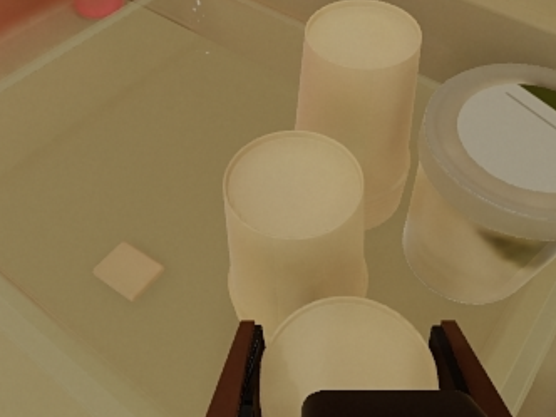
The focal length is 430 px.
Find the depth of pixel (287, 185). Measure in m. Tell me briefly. 0.16 m from the camera.
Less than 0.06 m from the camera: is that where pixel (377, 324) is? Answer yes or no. No
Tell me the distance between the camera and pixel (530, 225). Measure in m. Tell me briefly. About 0.15 m.
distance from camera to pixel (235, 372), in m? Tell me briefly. About 0.10 m from the camera.
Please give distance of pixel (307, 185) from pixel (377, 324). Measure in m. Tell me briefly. Just about 0.06 m.
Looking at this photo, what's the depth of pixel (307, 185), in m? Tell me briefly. Roughly 0.16 m from the viewpoint.
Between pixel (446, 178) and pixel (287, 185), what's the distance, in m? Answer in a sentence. They're about 0.06 m apart.
